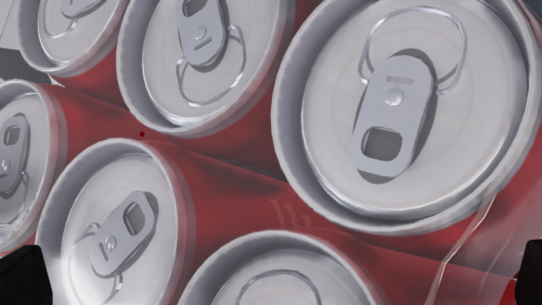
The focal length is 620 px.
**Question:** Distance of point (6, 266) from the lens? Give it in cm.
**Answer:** Somewhere near 10 centimeters.

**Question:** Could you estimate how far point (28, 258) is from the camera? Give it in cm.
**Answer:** 11 centimeters or so.

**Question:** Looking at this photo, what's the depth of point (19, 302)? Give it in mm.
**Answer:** Around 105 millimeters.

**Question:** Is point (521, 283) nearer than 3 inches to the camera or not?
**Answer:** Nope

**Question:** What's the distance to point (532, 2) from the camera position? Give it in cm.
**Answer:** It's 26 centimeters away.

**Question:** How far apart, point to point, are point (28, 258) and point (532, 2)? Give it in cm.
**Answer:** That's roughly 23 centimeters.

